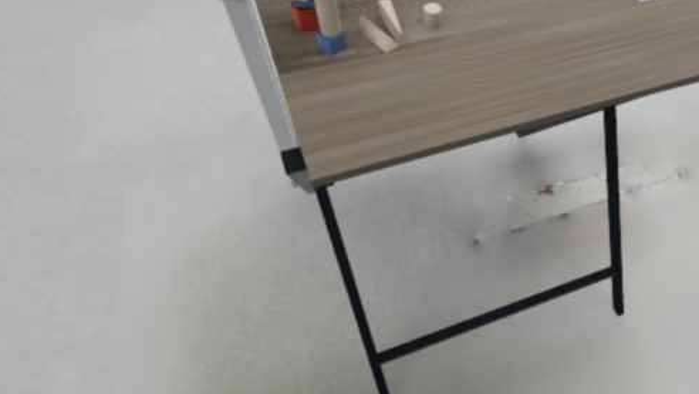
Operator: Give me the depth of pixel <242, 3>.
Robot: about 106.7 cm
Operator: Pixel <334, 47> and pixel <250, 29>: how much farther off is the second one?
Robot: about 33.0 cm
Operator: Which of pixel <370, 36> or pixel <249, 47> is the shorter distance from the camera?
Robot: pixel <370, 36>
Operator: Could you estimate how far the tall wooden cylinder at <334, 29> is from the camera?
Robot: about 76.4 cm
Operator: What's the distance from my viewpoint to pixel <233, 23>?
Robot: about 110.1 cm
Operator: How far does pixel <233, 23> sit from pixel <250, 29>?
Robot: about 3.3 cm
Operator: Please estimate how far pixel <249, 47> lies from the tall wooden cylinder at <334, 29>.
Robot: about 43.5 cm
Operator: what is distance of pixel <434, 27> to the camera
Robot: about 80.9 cm
